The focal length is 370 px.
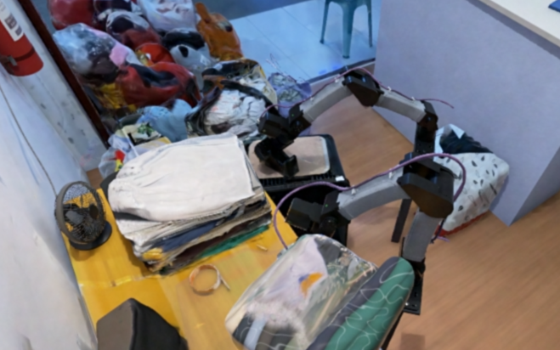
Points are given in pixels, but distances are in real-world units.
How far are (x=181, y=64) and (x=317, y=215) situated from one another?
7.237 ft

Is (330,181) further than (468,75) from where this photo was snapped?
No

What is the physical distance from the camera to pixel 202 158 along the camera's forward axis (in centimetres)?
110.3

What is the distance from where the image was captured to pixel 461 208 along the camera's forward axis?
5.729 ft

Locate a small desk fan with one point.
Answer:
[97, 232]

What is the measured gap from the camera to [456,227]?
6.037 ft

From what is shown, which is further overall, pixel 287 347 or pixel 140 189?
pixel 140 189

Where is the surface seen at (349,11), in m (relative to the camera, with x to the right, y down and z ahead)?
(0.554, -1.237, 2.975)

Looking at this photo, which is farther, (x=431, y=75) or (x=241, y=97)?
(x=431, y=75)

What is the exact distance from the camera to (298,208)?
89.6 cm

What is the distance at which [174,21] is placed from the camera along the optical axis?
2957mm

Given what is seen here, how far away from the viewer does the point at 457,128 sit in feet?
6.29

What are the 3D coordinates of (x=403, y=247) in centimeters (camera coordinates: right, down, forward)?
(31.5, 18.6, 90.0)

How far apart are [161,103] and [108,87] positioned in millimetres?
373

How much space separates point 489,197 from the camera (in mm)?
1792

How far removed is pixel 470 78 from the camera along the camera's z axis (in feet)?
5.95

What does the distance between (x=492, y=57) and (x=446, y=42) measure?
0.943ft

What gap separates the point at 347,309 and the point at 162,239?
1.922ft

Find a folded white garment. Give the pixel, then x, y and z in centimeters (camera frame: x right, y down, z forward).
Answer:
[217, 172], at (-16.1, -0.2, 106.6)
